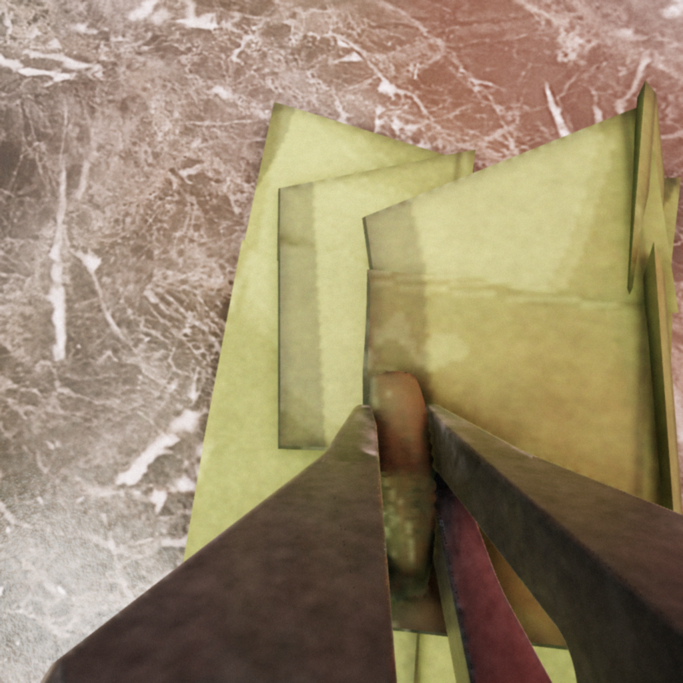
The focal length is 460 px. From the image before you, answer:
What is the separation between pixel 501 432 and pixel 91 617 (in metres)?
0.154

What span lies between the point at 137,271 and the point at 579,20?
225mm

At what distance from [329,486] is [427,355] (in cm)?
6.1

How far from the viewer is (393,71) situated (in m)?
0.206

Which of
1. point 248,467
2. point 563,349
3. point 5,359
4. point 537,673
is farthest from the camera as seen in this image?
point 5,359

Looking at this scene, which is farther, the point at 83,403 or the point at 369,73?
the point at 369,73

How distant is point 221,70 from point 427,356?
0.591 feet

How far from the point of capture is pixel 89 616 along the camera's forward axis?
0.159 meters

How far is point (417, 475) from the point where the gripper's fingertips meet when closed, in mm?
19

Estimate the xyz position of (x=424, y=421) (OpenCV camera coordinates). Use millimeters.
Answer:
(16, 15, 88)

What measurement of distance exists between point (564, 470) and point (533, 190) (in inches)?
3.39

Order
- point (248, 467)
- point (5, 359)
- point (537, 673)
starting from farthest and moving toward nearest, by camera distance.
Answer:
point (5, 359), point (248, 467), point (537, 673)

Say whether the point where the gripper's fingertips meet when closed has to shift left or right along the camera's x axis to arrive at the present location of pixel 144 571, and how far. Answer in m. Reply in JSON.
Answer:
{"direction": "left", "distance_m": 0.081}

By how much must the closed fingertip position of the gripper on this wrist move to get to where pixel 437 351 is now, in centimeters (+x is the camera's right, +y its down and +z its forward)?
(1.1, -1.7, 0.7)

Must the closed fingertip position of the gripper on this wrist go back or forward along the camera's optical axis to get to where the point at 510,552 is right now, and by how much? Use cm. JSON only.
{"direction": "back", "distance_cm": 4.8}

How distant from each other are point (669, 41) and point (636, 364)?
19.0 cm

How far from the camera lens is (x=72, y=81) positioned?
0.212 meters

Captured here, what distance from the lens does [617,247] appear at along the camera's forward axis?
0.108 meters

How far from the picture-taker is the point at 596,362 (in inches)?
3.99

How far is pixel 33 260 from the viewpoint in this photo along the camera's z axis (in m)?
0.191

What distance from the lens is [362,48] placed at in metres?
0.209

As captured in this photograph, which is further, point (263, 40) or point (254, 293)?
point (263, 40)

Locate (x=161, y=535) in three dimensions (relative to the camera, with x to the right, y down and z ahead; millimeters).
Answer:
(-64, 69, 164)

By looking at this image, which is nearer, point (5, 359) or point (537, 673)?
point (537, 673)

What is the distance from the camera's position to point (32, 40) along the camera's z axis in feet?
0.716

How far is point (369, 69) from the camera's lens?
20.6 centimetres

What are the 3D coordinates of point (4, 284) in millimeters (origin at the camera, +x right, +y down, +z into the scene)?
(-139, -23, 189)
